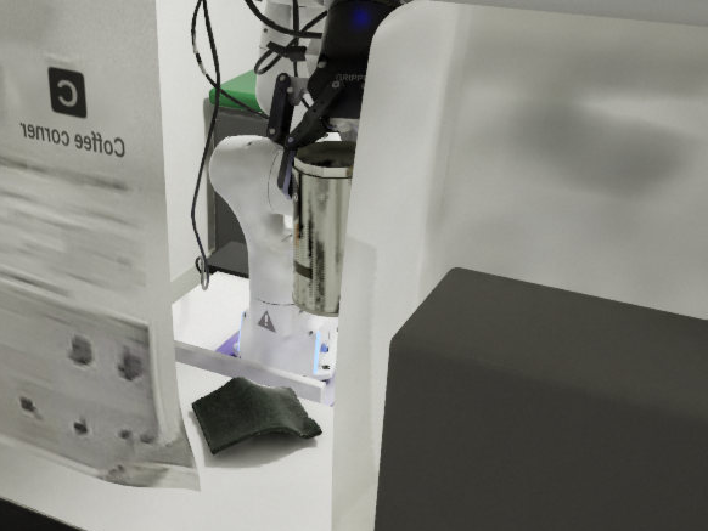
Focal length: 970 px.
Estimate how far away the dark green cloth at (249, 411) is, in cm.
126.8
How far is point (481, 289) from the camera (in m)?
0.53
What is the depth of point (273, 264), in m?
1.51
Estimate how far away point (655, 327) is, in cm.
49.6
